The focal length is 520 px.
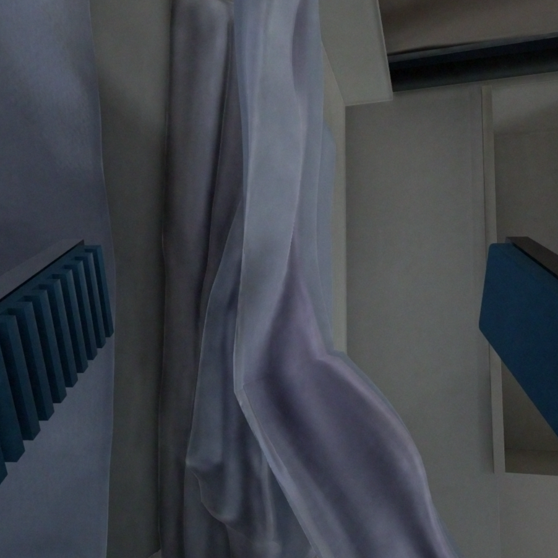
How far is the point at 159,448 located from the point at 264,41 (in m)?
0.26

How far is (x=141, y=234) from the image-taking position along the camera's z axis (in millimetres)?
300

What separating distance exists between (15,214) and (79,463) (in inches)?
3.80

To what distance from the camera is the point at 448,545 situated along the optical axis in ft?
0.39

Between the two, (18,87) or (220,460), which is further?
(220,460)

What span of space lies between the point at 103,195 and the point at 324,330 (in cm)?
15.1

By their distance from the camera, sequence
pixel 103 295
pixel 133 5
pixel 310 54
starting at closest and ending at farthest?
pixel 103 295 < pixel 310 54 < pixel 133 5

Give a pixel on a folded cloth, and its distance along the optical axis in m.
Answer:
(284, 375), 0.120 m

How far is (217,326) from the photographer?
28.5cm

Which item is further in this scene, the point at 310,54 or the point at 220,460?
the point at 220,460

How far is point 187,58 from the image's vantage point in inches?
13.05

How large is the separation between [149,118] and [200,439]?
0.19 meters

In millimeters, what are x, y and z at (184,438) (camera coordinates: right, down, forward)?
(-55, 93, 301)

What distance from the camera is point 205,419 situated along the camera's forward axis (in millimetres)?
267

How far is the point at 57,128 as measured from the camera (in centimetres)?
21.7

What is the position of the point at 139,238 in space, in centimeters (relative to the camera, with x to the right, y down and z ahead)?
(-7.9, -2.3, 29.7)

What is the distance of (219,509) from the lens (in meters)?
0.26

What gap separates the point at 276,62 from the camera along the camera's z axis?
10.9 cm
